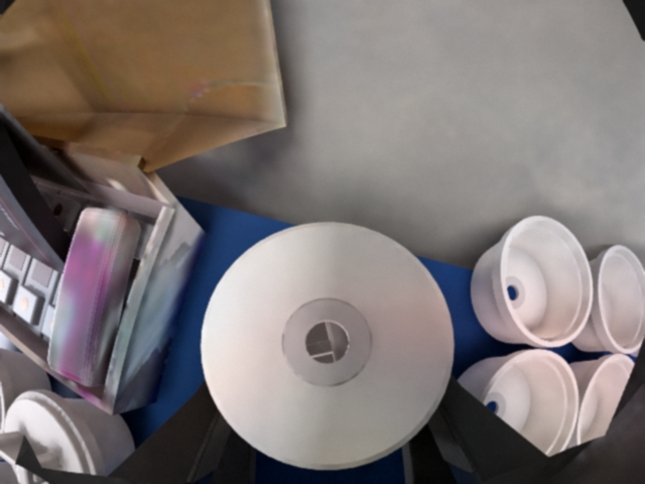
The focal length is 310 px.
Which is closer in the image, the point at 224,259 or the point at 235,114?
the point at 235,114

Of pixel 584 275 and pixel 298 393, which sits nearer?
pixel 298 393

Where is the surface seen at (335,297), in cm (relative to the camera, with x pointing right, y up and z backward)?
(0.2, -0.9, -5.2)

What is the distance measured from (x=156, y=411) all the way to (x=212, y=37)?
13.1 centimetres

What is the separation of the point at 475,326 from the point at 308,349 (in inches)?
3.44

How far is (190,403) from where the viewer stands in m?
0.063

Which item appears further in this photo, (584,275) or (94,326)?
(584,275)

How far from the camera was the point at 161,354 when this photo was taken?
0.103 m

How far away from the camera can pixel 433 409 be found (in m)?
0.045

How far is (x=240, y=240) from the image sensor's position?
0.126 m

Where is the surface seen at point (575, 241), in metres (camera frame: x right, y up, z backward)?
(0.104, 0.000, -0.098)

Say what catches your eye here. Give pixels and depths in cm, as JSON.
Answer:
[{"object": "white cup", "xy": [337, 272], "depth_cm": 5.4}]

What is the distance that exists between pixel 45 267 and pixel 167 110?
0.286ft

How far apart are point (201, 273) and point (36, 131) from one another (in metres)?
0.090

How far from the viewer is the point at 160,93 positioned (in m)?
0.078

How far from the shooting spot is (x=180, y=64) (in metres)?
0.067

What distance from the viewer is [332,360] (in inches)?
2.82

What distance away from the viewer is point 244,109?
0.084m
